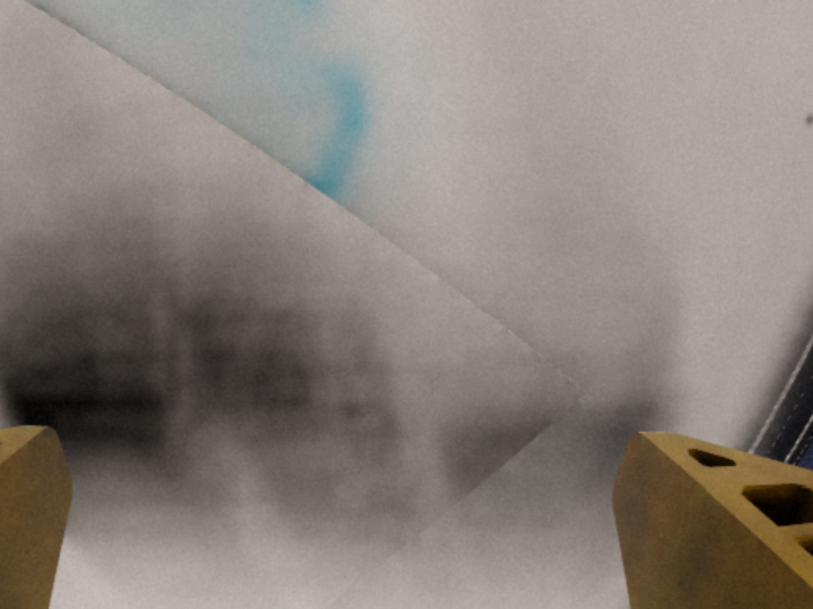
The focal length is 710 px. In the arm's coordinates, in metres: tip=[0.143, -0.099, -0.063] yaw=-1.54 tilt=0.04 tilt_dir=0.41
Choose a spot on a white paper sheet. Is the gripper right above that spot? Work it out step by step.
White paper sheet: at (275, 435)
Where the gripper would land: (340, 419)
Offset right in the image ≈ -0.009 m
Offset up in the image ≈ -0.004 m
Image right, in the arm's axes = (cos(yaw), sin(yaw)) = (cos(-1.54), sin(-1.54)) = (0.031, -1.000)
Image up, in the arm's axes = (-sin(yaw), cos(yaw)) = (1.000, 0.031)
Move = offset right × image right + offset up × image up = -0.009 × (0.031, -1.000) + (-0.004) × (1.000, 0.031) = (-0.004, 0.009) m
Target = tip + move = (0.143, -0.099) + (-0.004, 0.009) = (0.139, -0.090) m
Distance to move = √((-0.004)² + 0.009²) = 0.010 m
Lined up (within 0.02 m)? 0.010 < 0.02, so yes
